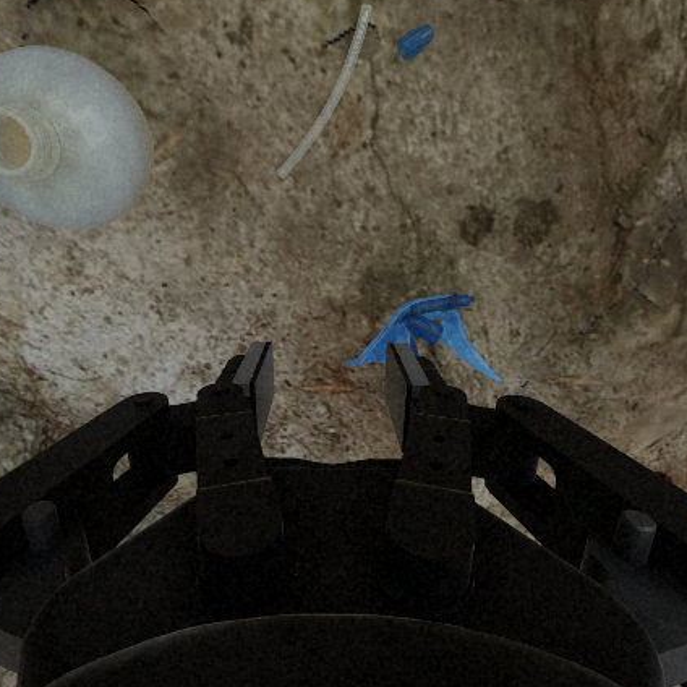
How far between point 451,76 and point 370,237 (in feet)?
0.316

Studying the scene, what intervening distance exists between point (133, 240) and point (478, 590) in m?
0.266

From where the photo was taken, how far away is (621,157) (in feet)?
0.918

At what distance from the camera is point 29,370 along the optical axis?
0.939 feet

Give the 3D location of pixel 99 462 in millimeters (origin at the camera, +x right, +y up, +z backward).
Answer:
(-50, -24, -89)

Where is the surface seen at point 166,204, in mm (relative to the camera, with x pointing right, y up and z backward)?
(-106, 83, -257)

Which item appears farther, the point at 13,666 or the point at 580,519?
the point at 580,519

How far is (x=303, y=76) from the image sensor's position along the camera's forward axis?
0.241 meters

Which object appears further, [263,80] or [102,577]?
[263,80]

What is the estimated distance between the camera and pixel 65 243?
0.847ft

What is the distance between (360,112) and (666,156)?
0.188m

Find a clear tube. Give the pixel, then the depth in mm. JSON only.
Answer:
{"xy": [349, 60], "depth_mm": 236}

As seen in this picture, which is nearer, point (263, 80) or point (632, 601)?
point (632, 601)

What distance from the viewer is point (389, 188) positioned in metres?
0.270

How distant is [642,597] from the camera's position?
0.072 metres

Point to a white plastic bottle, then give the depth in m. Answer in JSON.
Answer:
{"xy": [68, 141], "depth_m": 0.181}

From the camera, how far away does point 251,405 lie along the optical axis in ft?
0.411

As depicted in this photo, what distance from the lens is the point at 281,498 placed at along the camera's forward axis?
3.14 inches

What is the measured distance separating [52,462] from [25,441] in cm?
26.2
